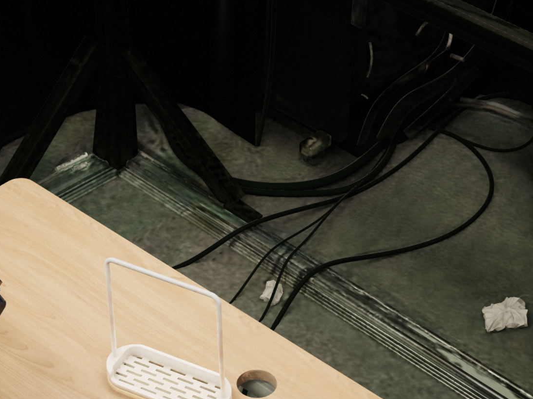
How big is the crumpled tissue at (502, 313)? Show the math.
True size ≈ 8.4 cm
Endpoints: (484, 317), (527, 309)
Apparent size = √((527 - 484)² + (317 - 309)²) = 44 px
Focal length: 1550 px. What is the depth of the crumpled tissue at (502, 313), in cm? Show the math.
Distance from the camera = focal length · true size / apparent size = 1550 · 8.4 / 44 = 295.9 cm
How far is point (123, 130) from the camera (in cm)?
320.8
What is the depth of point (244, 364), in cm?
192.9
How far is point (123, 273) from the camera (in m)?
2.070
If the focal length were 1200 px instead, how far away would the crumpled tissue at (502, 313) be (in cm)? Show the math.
Distance from the camera = focal length · true size / apparent size = 1200 · 8.4 / 44 = 229.1 cm
